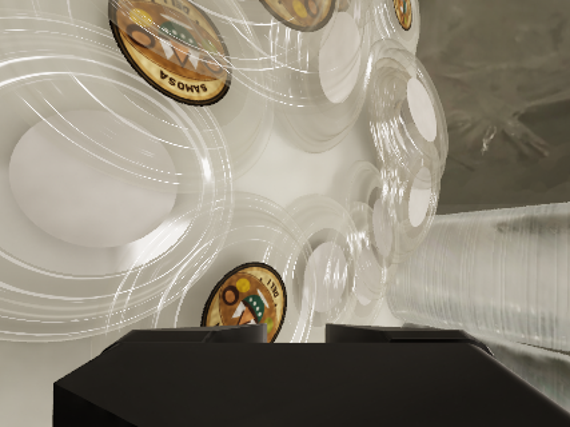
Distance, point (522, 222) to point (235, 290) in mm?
about 294 millimeters
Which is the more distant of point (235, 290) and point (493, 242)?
point (493, 242)
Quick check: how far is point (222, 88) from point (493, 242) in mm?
about 296 millimeters
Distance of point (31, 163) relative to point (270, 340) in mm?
about 156 millimeters
